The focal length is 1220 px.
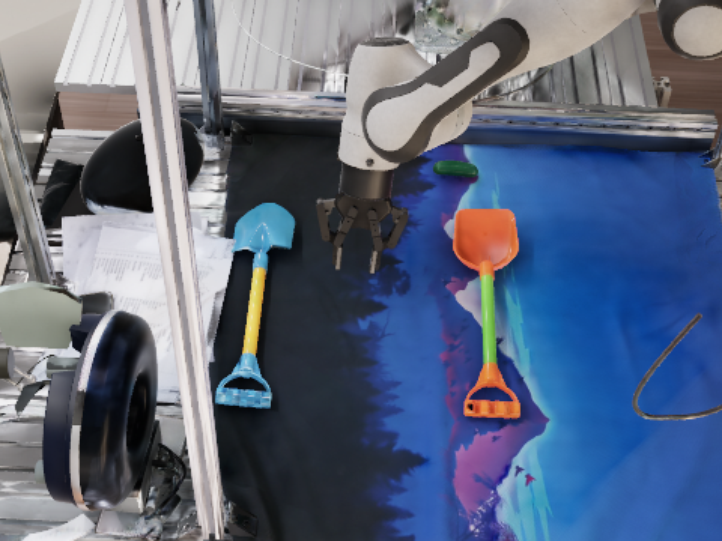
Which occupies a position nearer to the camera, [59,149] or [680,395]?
[680,395]

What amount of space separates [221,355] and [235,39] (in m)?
0.68

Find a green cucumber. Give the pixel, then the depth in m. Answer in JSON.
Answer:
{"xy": [455, 167], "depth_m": 2.034}

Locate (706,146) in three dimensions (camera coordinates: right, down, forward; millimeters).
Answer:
(596, -214, 2092)

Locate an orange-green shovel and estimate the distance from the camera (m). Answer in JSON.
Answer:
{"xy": [494, 247], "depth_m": 1.916}

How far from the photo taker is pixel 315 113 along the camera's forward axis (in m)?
2.08

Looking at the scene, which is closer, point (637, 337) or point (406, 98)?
point (406, 98)

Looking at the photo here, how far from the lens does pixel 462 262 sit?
189.8 centimetres

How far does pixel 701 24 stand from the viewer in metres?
1.37

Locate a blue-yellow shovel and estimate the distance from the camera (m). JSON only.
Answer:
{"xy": [259, 220], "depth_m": 1.936}

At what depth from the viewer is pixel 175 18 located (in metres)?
2.23

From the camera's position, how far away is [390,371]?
5.772 feet

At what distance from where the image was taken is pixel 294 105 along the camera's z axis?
2060 millimetres

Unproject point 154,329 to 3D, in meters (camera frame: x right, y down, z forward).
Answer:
(-0.304, 0.087, 1.792)

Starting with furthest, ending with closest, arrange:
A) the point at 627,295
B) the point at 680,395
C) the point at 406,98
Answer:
the point at 627,295, the point at 680,395, the point at 406,98

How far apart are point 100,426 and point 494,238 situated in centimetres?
76.0

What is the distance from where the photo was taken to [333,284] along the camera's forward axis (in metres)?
1.87

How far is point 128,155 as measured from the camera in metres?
1.94

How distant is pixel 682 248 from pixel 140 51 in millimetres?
1172

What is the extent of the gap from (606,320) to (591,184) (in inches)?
12.03

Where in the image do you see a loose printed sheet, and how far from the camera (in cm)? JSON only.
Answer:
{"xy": [84, 235], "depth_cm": 190.9}
